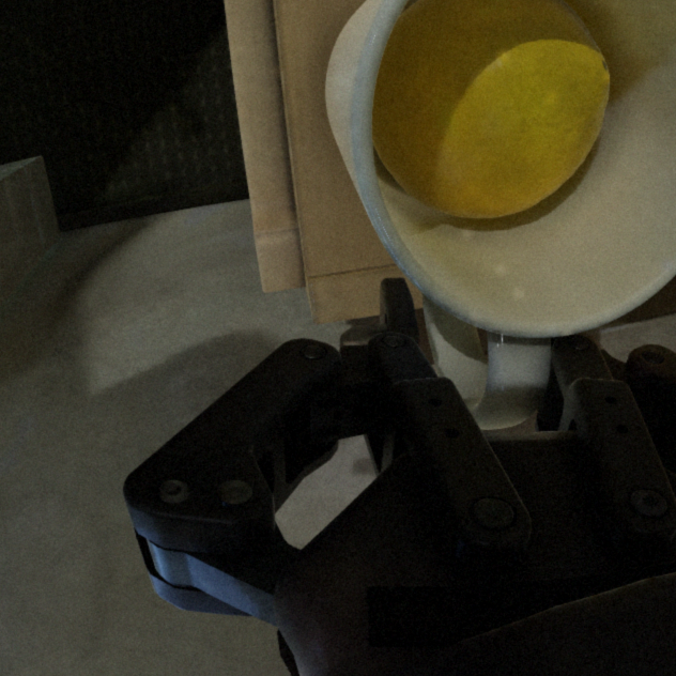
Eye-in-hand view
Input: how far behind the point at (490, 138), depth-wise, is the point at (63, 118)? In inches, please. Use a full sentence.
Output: Taking the point at (490, 138) as the reference, the point at (63, 118) is farther away by 26 inches.
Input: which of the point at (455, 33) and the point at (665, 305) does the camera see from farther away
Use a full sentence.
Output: Between the point at (455, 33) and the point at (665, 305), the object deeper in the scene is the point at (665, 305).
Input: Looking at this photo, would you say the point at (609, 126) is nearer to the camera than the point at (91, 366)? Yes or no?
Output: yes
